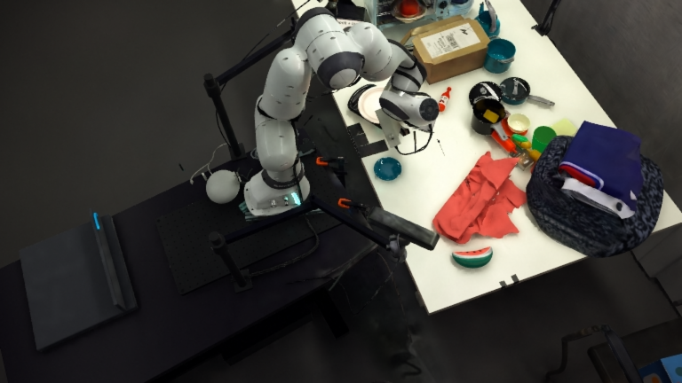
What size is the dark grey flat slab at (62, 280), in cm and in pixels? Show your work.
Physical size ~ 31.7 cm
Edge pixels: (26, 291), (125, 263)
Apparent size = sqrt((125 - 26)**2 + (291 - 263)**2) = 103 px
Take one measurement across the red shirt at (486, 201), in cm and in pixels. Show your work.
Physical size ~ 20.2 cm
Edge pixels: (461, 182), (510, 219)
Apparent size = sqrt((510 - 461)**2 + (219 - 182)**2) = 61 px
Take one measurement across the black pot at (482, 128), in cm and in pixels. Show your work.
Physical size ~ 13.2 cm
Edge pixels: (486, 135), (496, 100)
Apparent size = sqrt((496 - 486)**2 + (135 - 100)**2) = 36 px
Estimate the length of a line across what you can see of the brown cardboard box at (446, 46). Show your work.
Physical size ~ 23.3 cm
Edge pixels: (438, 21), (456, 76)
Apparent size = sqrt((456 - 438)**2 + (76 - 21)**2) = 58 px
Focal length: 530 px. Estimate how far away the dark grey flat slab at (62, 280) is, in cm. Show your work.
Distance from the camera = focal length * physical size / apparent size = 530 * 31.7 / 103 = 163.1 cm
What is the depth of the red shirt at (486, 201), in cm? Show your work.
Distance from the camera = focal length * physical size / apparent size = 530 * 20.2 / 61 = 175.5 cm
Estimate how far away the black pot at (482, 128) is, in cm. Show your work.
Distance from the camera = focal length * physical size / apparent size = 530 * 13.2 / 36 = 194.3 cm
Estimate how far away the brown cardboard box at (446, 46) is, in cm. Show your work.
Distance from the camera = focal length * physical size / apparent size = 530 * 23.3 / 58 = 212.9 cm
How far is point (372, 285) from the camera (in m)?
2.477
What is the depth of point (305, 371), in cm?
230.2
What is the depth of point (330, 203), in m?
1.826
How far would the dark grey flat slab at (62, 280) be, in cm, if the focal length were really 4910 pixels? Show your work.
Distance from the camera = focal length * physical size / apparent size = 4910 * 31.7 / 103 = 1511.1 cm
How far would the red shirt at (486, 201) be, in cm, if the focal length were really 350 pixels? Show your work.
Distance from the camera = focal length * physical size / apparent size = 350 * 20.2 / 61 = 115.9 cm
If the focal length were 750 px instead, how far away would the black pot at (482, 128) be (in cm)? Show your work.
Distance from the camera = focal length * physical size / apparent size = 750 * 13.2 / 36 = 275.0 cm
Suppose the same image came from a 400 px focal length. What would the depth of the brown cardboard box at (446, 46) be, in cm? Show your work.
Distance from the camera = focal length * physical size / apparent size = 400 * 23.3 / 58 = 160.7 cm
